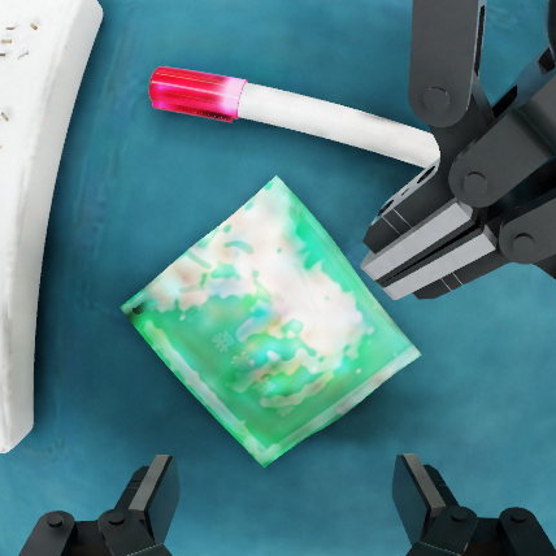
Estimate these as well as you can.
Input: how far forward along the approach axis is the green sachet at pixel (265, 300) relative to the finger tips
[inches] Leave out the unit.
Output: 0.8
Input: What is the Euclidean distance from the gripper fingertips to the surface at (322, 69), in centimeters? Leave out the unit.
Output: 16.6
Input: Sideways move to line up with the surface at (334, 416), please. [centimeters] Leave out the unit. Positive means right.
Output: +2.2
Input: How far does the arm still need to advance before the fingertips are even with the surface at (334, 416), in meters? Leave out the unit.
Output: 0.024
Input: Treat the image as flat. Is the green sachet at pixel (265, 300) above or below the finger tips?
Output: above
